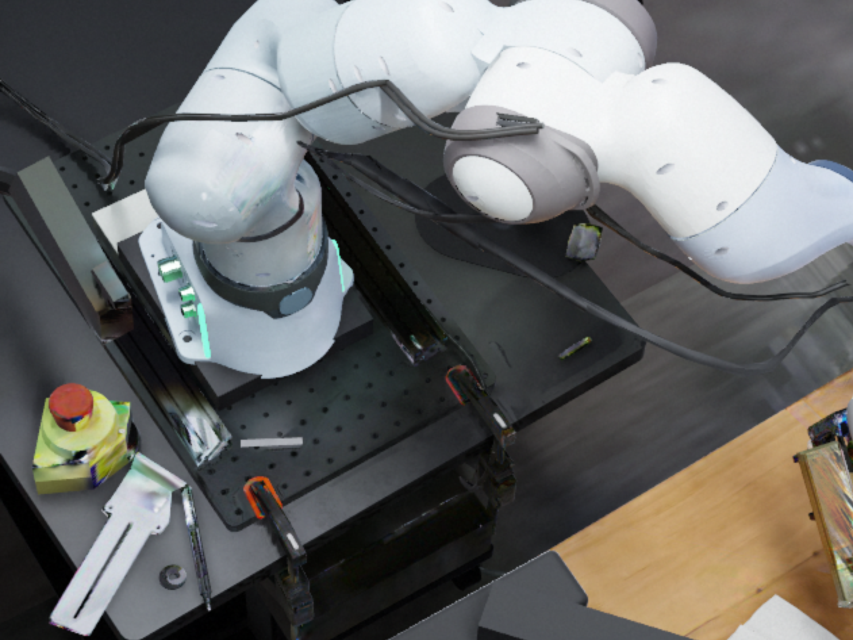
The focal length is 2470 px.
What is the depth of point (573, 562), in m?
2.33
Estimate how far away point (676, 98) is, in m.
1.85
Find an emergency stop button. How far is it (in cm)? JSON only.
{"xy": [77, 449], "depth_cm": 228.7}
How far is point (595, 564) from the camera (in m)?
2.33
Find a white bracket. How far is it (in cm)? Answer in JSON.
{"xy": [150, 487], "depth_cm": 234.1}
